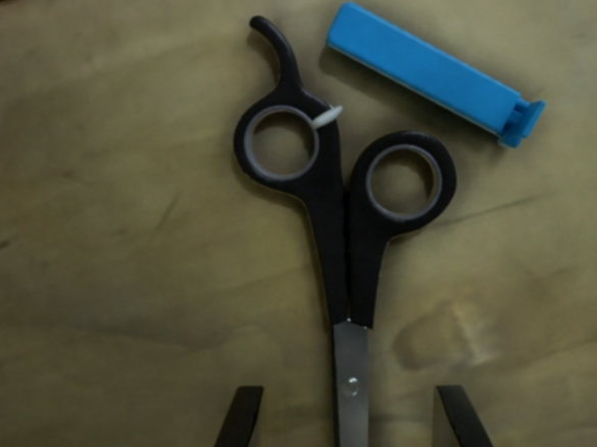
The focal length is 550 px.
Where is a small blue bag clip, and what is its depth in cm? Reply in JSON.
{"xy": [424, 75], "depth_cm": 14.5}
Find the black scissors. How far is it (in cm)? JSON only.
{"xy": [363, 252], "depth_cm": 15.3}
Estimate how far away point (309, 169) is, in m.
0.151
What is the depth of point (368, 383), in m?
0.166
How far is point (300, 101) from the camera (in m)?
0.148
